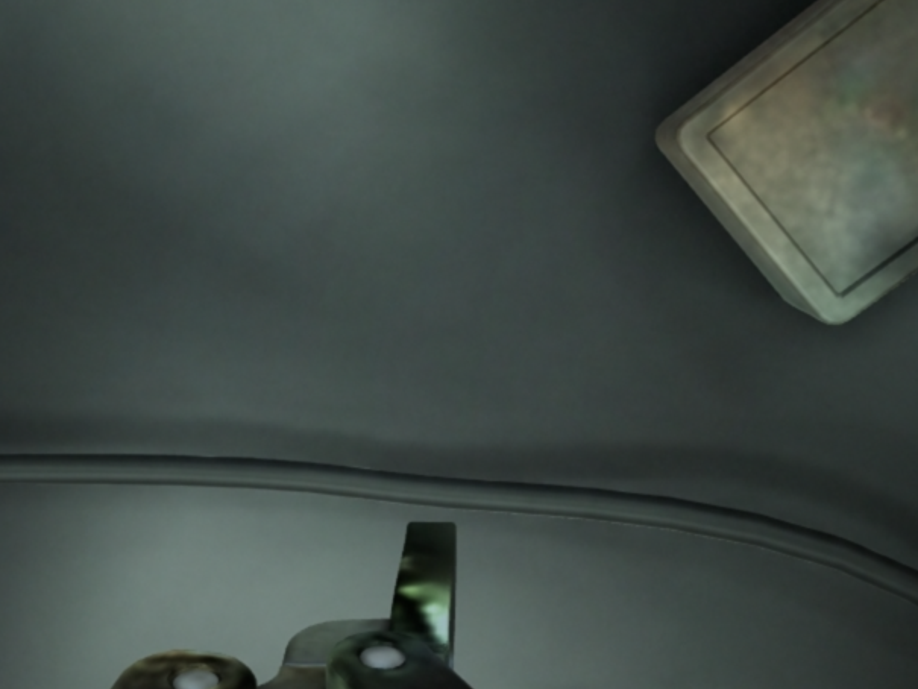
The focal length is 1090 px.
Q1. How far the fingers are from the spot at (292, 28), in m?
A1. 0.144 meters

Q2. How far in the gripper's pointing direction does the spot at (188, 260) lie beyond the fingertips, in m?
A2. 0.091 meters

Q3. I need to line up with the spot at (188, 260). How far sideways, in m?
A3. left: 0.096 meters

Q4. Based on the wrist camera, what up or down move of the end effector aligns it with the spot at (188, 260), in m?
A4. up: 0.032 meters

